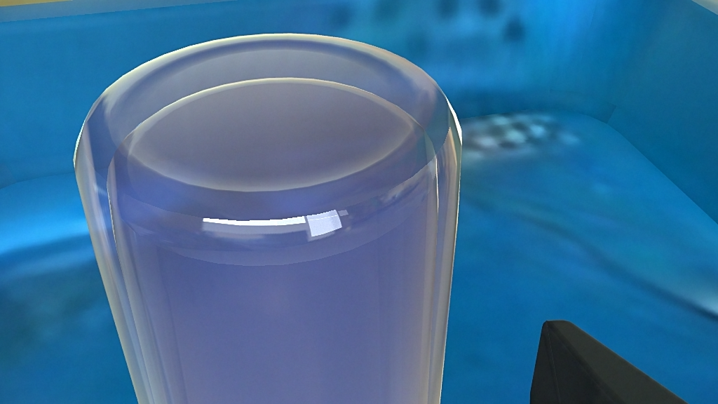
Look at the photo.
viewer distance to the spot at (716, 145) - 0.30 m
the spot at (327, 1) z distance from camera - 0.32 m
the spot at (561, 19) distance from viewpoint - 0.36 m
the spot at (522, 238) camera depth - 0.29 m
further back: the spot at (463, 160) or the spot at (41, 402) - the spot at (463, 160)
